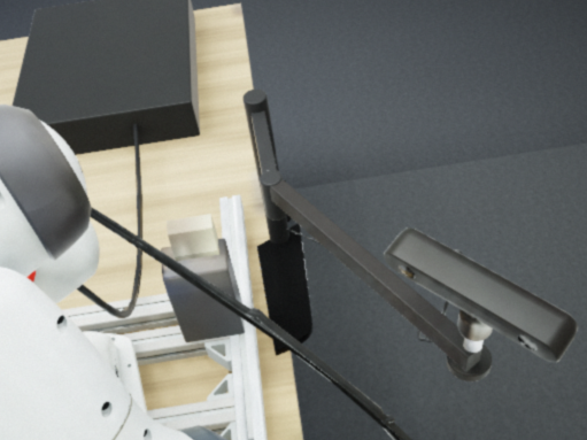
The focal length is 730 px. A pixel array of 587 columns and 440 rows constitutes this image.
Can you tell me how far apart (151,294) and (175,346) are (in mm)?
146

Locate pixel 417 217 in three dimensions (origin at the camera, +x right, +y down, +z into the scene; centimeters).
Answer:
(38.6, -0.7, 226.6)

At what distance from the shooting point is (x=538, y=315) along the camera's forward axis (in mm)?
591

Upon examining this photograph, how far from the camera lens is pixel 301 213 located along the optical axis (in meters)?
0.844

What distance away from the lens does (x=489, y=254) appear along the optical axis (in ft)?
7.030

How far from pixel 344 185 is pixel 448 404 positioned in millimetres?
831

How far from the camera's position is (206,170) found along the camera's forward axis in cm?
139.4

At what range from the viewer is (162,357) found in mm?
1106

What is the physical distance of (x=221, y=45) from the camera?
1671 mm

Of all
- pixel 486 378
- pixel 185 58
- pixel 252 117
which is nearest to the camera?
pixel 252 117

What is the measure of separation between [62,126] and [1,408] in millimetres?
1140

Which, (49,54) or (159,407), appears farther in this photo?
(49,54)

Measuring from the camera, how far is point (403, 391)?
1876 mm

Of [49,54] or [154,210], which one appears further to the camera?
[49,54]

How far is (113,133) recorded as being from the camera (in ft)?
4.697

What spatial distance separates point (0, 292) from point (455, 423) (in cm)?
161.3

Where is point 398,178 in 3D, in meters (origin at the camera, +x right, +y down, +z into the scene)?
(0.343, -0.136, 2.389)

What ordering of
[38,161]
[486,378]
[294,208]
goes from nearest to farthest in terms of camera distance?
[38,161] < [294,208] < [486,378]

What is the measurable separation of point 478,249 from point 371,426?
0.648 m

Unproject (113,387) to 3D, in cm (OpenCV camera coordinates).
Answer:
(-9.6, 9.0, 39.1)

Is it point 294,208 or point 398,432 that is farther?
point 294,208

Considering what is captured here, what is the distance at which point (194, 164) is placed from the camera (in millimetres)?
1408

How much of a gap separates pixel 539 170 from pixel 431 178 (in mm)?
346
